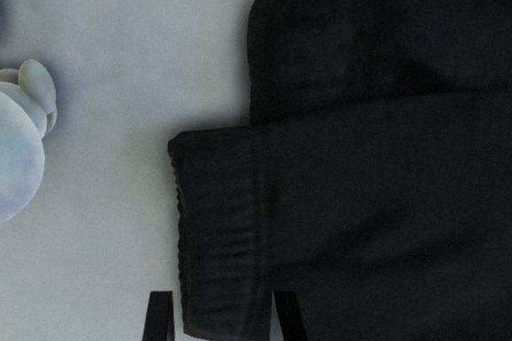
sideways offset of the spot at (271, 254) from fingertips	Right by 1 inch.
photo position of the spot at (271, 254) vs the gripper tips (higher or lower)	Higher.
